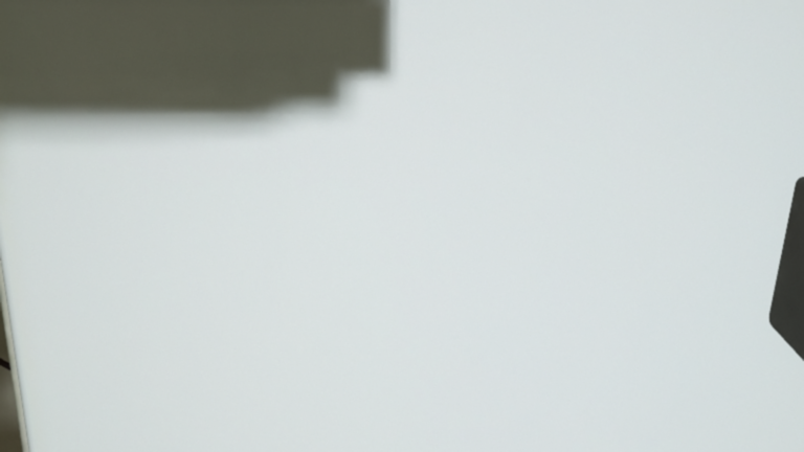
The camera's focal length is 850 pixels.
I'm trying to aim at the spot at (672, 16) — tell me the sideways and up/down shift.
0.072 metres to the right; 0.008 metres up
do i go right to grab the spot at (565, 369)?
Yes
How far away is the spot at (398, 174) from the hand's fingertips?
0.123 metres
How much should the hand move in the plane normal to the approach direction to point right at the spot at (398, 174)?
0.008 metres to the right; 0.031 metres down
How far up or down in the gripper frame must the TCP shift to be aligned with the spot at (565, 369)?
0.088 metres down
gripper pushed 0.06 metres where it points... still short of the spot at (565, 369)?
Yes
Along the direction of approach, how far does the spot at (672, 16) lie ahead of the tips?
0.117 metres
